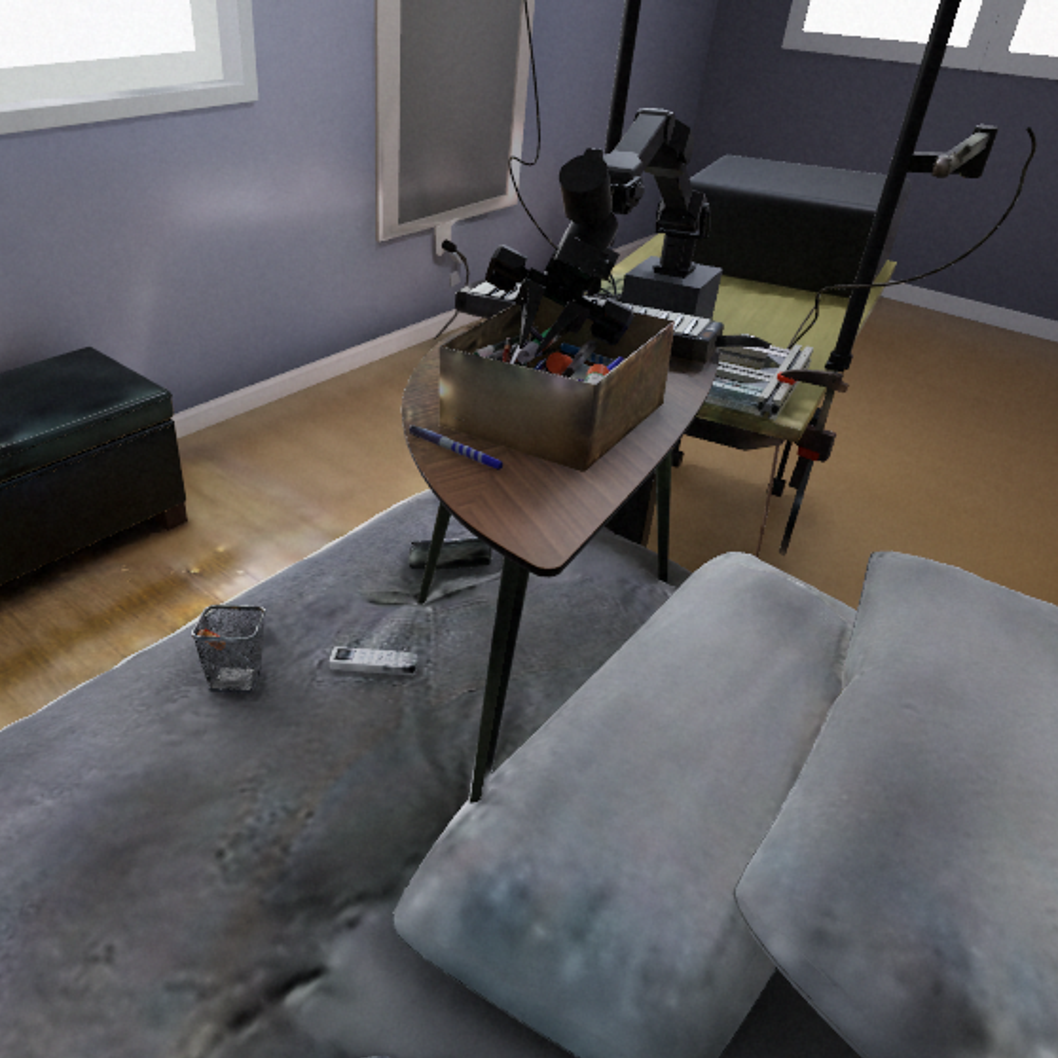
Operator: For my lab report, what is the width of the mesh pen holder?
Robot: Something like 10.3 cm.
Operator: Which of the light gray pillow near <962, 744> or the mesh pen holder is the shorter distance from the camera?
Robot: Looks like the light gray pillow.
